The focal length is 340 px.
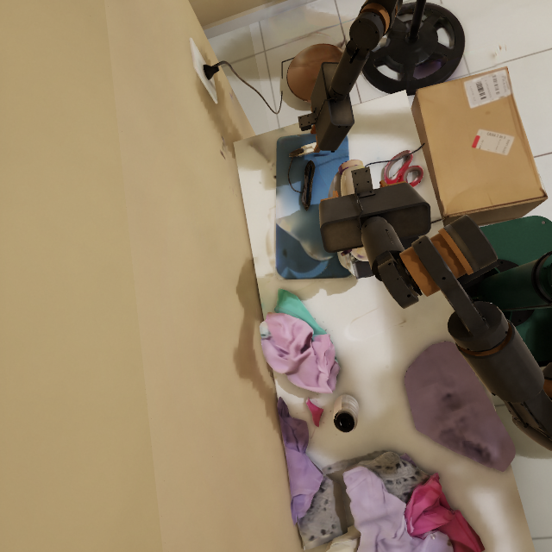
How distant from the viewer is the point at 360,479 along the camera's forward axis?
68.0 cm

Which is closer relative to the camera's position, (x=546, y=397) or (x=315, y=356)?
(x=546, y=397)

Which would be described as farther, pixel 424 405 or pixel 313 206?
pixel 313 206

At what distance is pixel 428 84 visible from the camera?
63.47 inches

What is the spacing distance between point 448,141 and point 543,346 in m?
0.837

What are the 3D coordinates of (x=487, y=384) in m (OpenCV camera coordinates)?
(0.242, 0.124, 0.392)

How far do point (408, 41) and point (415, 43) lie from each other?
0.109 ft

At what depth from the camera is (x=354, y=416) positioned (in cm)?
63.4

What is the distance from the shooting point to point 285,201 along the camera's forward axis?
0.852 metres

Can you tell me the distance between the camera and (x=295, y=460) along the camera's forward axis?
0.737 meters

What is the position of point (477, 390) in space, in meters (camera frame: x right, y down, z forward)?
(0.406, 0.230, 0.691)

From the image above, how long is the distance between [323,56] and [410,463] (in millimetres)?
1767

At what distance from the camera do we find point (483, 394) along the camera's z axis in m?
0.687

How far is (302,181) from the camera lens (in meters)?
0.850

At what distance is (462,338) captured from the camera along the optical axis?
1.188 ft

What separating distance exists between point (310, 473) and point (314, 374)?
0.205 metres

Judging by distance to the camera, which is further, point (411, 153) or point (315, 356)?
point (411, 153)
